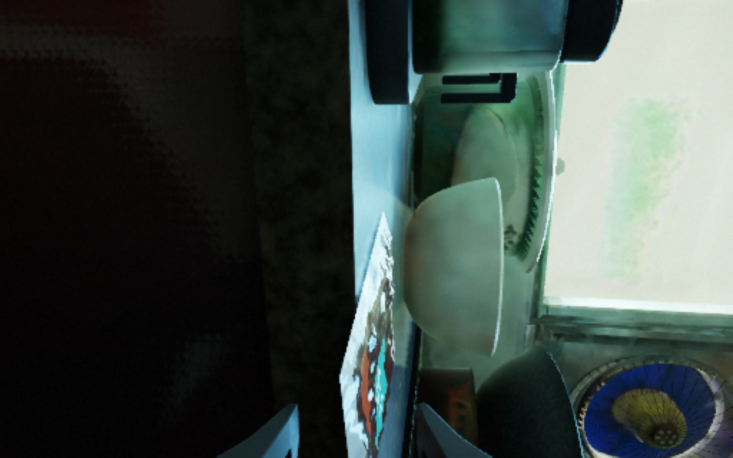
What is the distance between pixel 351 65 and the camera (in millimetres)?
162

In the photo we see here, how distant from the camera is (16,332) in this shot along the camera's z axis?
0.255 meters

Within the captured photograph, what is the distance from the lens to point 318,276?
18.5cm

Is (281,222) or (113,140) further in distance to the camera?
(113,140)

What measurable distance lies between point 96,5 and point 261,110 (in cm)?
9.5

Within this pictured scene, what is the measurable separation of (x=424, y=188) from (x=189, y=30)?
343 millimetres

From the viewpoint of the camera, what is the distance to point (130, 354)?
24.7 centimetres

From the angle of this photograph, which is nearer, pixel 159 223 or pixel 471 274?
pixel 159 223

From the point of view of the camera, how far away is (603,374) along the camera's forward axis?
83.9 centimetres

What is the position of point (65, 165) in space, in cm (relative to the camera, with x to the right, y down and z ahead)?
(-14.1, -3.0, 22.1)

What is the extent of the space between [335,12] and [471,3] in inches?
2.45

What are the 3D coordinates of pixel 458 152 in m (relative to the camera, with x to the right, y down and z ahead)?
(0.096, -0.080, 0.491)

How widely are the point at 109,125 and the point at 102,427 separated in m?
0.170

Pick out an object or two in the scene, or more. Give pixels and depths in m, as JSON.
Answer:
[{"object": "sauce packet", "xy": [367, 421], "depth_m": 0.186}, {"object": "enamel pot lid", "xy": [550, 143], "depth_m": 0.458}, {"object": "spice box rack", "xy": [388, 29], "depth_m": 0.181}, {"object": "white bowl", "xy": [440, 299], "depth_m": 0.371}]

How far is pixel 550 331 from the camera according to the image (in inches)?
31.45

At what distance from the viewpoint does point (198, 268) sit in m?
0.226

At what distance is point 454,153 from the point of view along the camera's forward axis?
492 mm

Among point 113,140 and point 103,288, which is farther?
point 103,288
